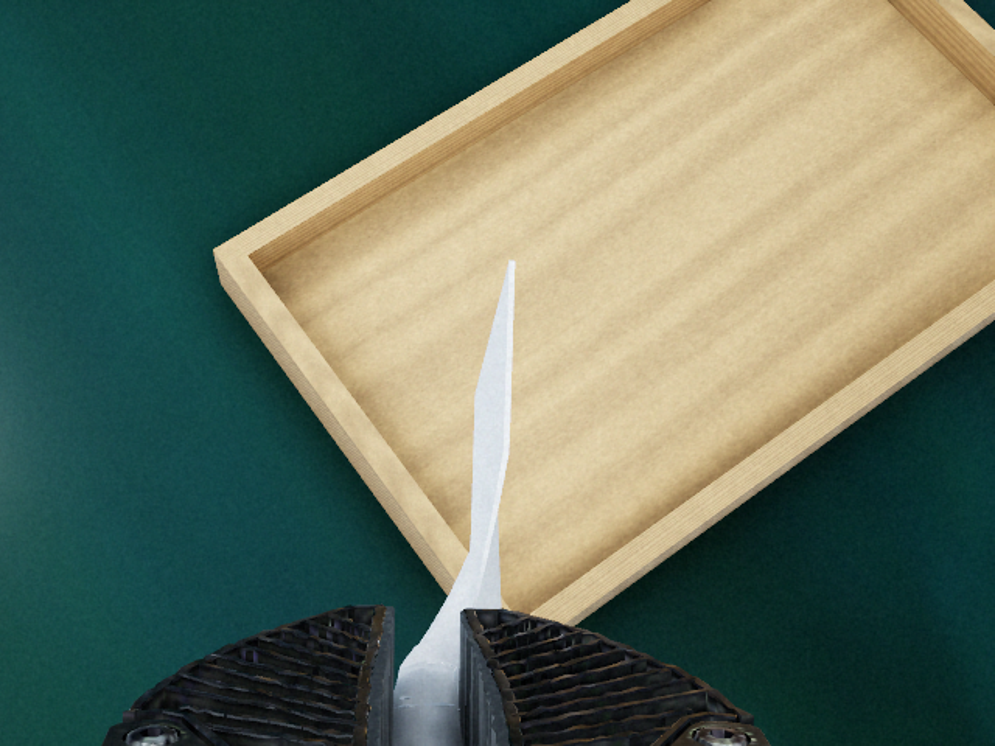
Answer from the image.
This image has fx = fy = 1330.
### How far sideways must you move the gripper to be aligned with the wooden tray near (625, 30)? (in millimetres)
76 mm to the right, approximately.

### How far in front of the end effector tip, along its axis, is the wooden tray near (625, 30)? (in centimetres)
Around 30.6 cm forward.

